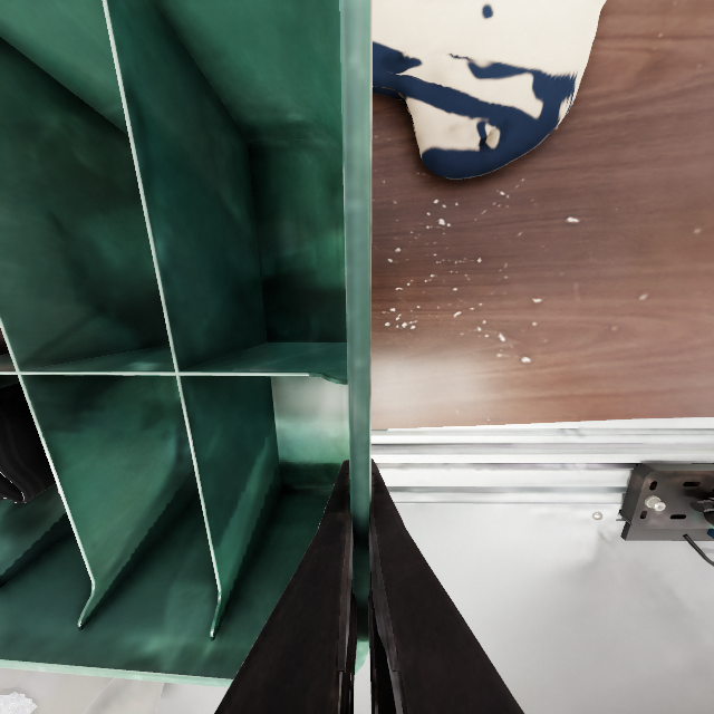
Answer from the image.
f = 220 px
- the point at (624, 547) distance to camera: 24.7 centimetres.
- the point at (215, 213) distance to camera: 9.1 centimetres.
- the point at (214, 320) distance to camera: 9.0 centimetres.
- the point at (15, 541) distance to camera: 11.2 centimetres.
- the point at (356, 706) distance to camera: 32.4 centimetres.
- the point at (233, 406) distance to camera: 10.3 centimetres.
